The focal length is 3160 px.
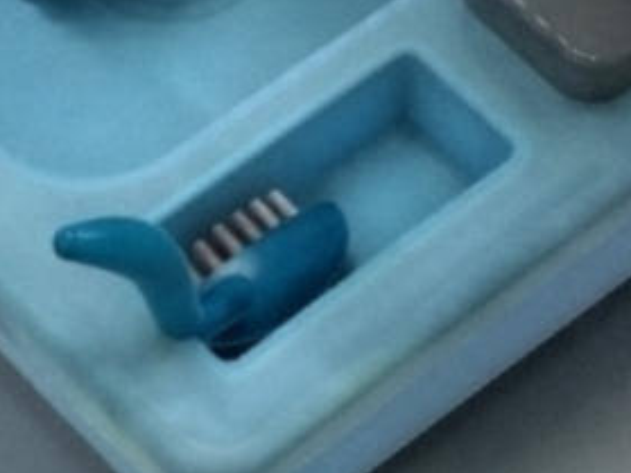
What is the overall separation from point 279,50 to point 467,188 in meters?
0.09

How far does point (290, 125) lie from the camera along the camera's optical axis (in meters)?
0.74

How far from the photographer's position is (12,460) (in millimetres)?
803

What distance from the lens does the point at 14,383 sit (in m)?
0.82

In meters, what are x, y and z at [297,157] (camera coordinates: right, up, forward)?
(-0.004, 0.019, 0.751)

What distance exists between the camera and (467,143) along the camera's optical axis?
2.485 ft

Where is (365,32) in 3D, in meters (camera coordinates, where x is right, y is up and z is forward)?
(0.012, 0.049, 0.756)

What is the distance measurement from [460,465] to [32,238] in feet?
0.47

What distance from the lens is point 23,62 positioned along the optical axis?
82.5 cm

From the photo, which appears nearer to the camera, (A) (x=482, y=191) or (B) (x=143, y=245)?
(B) (x=143, y=245)

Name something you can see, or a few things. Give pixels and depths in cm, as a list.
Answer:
- grey faucet (620, 7): 74.4 cm
- blue utensil (301, 252): 73.4 cm

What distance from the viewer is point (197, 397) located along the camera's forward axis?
700mm

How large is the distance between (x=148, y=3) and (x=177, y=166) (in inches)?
4.50

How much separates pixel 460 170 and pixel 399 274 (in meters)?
0.06

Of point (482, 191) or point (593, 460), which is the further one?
point (593, 460)

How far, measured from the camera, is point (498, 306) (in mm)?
729

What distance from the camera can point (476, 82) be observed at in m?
0.75
